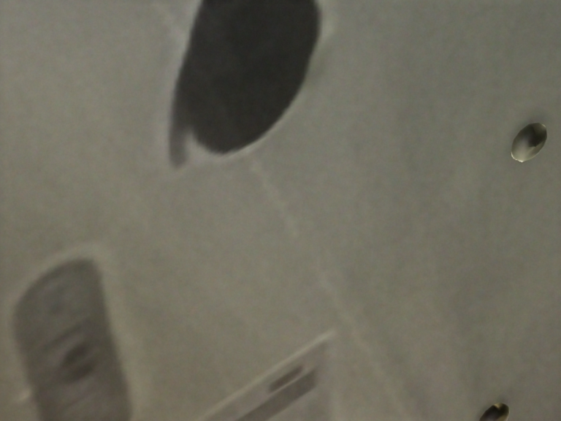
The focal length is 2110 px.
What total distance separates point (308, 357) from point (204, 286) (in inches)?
1.95

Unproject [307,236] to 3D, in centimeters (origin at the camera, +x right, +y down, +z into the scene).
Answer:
(0.6, 0.5, 42.9)

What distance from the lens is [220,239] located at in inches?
16.13

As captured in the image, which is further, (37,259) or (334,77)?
(334,77)

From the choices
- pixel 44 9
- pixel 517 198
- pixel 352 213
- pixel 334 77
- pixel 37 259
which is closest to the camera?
pixel 44 9

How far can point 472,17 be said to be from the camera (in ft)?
1.378

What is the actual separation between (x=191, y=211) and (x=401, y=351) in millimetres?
100

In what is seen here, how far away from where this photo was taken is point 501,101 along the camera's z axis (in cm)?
44.6

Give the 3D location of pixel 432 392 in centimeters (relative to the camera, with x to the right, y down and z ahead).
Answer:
(3.6, 4.3, 50.3)

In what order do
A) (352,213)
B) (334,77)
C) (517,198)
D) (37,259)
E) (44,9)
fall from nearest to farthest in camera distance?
(44,9) → (37,259) → (334,77) → (352,213) → (517,198)

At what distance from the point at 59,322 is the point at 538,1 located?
0.120 meters

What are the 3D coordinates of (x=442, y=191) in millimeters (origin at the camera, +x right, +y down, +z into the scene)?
(35, -4, 452)

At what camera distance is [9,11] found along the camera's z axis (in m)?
0.335

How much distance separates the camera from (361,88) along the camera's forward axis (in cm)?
41.0

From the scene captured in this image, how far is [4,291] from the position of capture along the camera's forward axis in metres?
0.376

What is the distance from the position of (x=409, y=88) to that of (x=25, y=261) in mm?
91

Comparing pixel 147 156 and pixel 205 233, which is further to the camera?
pixel 205 233

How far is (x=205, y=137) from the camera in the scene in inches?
15.25

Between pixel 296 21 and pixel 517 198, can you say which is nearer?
pixel 296 21

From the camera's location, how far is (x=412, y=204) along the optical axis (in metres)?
0.447

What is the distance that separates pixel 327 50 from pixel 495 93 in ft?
0.195

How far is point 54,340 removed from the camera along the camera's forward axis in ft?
1.294

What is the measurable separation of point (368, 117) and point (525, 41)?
0.140ft
